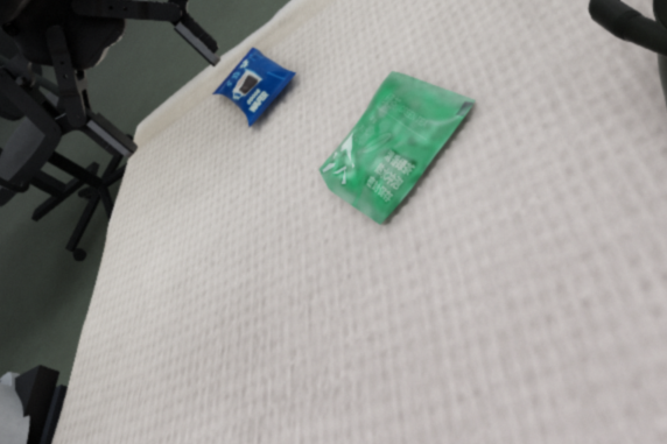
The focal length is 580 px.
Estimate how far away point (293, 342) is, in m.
0.353
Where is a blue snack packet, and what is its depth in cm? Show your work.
Location: (257, 74)
Opposite edges: (236, 104), (274, 60)
Size in the image = √((274 - 236)² + (104 - 60)²) = 58 px
Actual size ≈ 5.4 cm
Distance = focal length × actual size / size in the image = 580 × 5.4 / 58 = 54.0 cm
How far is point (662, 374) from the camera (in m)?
0.214
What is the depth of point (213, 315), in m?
0.423
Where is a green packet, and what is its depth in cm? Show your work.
Location: (360, 168)
Opposite edges: (348, 202), (434, 85)
Size in the image = √((434 - 348)² + (202 - 85)²) = 145 px
Actual size ≈ 9.4 cm
Distance = focal length × actual size / size in the image = 580 × 9.4 / 145 = 37.6 cm
